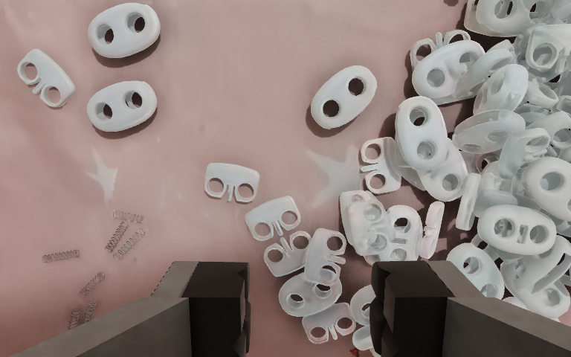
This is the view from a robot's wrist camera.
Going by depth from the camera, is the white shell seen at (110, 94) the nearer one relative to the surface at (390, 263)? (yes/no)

No.

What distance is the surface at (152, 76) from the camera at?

Roughly 13.1 cm.

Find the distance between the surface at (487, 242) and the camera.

Roughly 12.4 cm.

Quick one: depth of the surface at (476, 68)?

Roughly 11.3 cm.

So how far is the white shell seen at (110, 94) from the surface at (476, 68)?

Roughly 10.7 cm.

